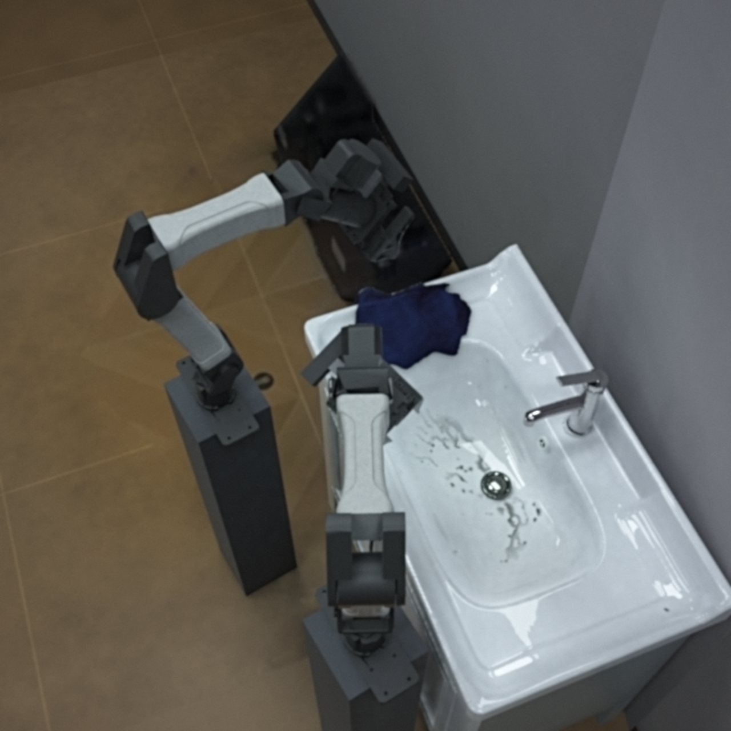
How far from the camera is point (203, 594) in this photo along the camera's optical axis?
89.36 inches

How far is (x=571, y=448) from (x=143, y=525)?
118.8 centimetres

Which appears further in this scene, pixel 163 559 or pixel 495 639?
pixel 163 559

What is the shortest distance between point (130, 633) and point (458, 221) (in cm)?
140.1

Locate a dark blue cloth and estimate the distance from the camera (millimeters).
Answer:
(429, 324), 1783 millimeters

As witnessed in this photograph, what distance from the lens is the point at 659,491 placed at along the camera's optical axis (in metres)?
1.54

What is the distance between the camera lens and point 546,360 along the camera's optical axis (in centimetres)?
175.3

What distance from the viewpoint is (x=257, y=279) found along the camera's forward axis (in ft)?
9.17

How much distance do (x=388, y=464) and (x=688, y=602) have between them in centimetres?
52.8

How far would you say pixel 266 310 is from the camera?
273.3cm

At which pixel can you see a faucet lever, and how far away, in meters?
(594, 381), 1.533 meters

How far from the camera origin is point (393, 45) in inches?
108.55

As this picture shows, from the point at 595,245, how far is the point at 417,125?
999mm

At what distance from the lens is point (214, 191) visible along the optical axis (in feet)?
9.82

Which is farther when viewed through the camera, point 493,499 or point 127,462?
point 127,462

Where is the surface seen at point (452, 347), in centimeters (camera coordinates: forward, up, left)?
(176.9, 3.4, -16.2)

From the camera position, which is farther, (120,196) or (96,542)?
(120,196)

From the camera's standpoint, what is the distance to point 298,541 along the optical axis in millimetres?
2343

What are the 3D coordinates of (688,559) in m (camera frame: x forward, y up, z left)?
(1.498, -0.307, -0.510)
